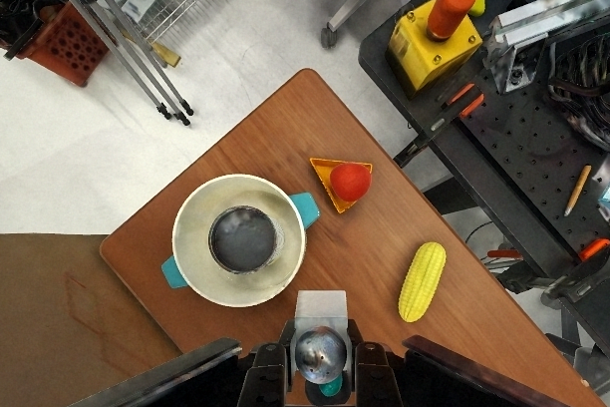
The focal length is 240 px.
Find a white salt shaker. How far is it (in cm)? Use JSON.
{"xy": [316, 329], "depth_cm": 11.4}
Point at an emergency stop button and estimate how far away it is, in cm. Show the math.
Pixel: (427, 30)
Edges: (418, 6), (459, 68)
Span in the image = √((459 - 418)² + (68 - 6)²) = 74 px
True span ≈ 8.9 cm
Distance = focal length × true span / span in the image = 240 × 8.9 / 74 = 28.9 cm
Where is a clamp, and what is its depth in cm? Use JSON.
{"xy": [571, 283], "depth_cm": 28.6}
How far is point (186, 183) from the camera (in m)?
0.284
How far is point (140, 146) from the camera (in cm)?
104.2
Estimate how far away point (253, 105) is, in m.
1.038
